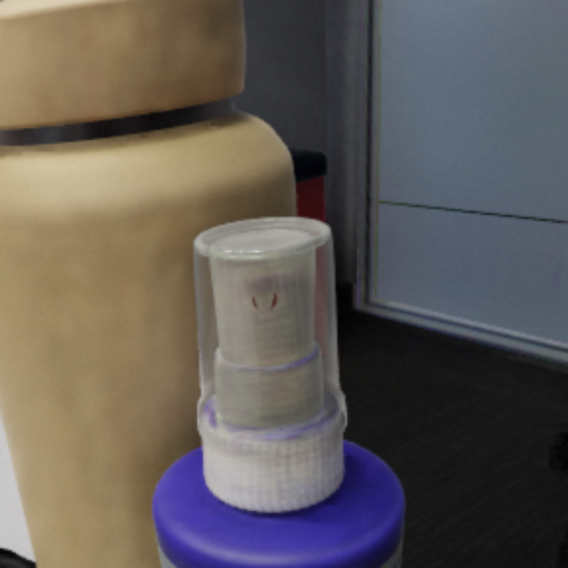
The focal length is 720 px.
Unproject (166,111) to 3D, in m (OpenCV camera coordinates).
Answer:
(-0.027, -0.037, 0.166)

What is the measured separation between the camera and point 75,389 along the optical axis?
16.4cm

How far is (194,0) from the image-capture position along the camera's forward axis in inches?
6.36

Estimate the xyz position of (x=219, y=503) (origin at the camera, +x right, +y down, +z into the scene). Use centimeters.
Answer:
(-1.2, 4.3, 13.8)

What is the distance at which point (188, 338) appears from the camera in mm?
164

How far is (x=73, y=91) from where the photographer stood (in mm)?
155

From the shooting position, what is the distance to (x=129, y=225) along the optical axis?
15.4cm

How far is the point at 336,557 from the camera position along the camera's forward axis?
0.414ft

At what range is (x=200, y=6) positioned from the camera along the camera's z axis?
0.163 m

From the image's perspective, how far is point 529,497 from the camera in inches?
64.36

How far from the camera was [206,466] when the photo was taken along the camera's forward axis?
141 millimetres
